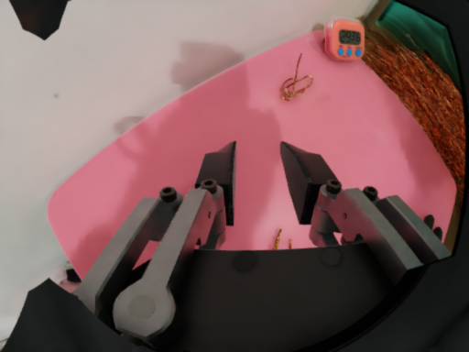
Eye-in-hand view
To reach the pink kitchen timer, the hand has to go right.
Looking down the gripper's axis, the fingertips are behind the pink kitchen timer by 18.6cm.
Measured at the fingertips, my distance to the surface at (359, 23) is 28.0cm.
To center the surface at (350, 24) on the tool axis, the gripper moves 14.4cm to the right and 12.4cm up.
The estimated depth of the surface at (350, 24) from the camera is 22.6cm.
Aligning the TCP with the surface at (76, 284) requires a shift to the left.
Counting only the direction the gripper points, the surface at (76, 284) is ahead of the jaw tips by 2.8cm.
